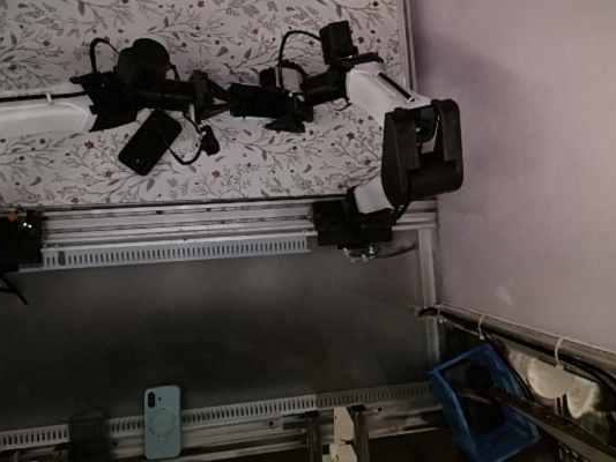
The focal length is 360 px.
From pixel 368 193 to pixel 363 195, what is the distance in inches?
0.87

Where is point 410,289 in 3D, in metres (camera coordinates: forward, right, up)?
(0.896, 0.255, -0.145)

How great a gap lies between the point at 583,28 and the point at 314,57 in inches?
21.98

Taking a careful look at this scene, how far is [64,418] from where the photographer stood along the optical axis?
774 millimetres

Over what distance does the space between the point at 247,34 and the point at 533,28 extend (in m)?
0.61

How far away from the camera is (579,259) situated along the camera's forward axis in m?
0.52

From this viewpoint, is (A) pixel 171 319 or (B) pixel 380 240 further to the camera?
(B) pixel 380 240

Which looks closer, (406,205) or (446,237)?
(406,205)

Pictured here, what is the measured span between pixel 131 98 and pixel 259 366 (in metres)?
0.61

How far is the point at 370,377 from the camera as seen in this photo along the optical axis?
0.87m

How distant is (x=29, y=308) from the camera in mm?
776

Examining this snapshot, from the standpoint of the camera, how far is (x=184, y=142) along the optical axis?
0.84 m

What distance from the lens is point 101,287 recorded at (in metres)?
0.80

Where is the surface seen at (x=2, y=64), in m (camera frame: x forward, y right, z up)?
(0.795, -0.680, 0.373)

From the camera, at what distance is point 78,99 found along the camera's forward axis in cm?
54.2

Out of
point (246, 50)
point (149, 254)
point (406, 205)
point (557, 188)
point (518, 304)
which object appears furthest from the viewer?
point (246, 50)

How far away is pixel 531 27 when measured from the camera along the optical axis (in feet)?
1.92
